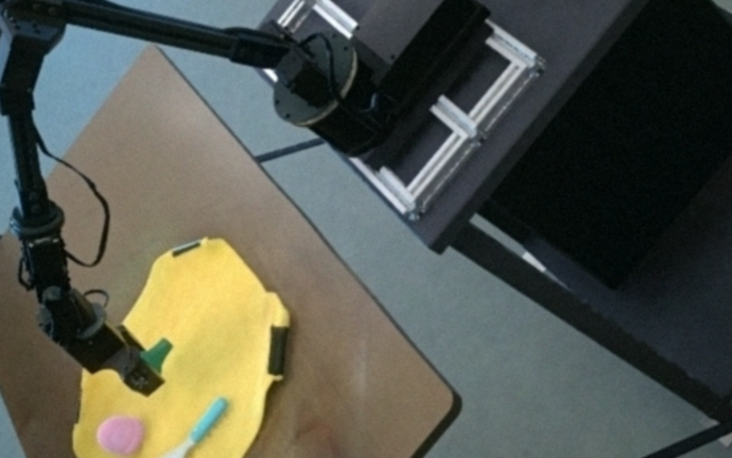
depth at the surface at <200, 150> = 1.47 metres
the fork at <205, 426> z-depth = 1.25 metres
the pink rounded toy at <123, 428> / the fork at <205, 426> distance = 0.11 metres
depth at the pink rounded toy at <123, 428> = 1.30 metres
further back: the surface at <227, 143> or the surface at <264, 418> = The surface at <227, 143>
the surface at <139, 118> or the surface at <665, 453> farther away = The surface at <139, 118>
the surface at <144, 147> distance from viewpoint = 1.56 metres
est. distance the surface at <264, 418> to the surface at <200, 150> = 0.39 metres
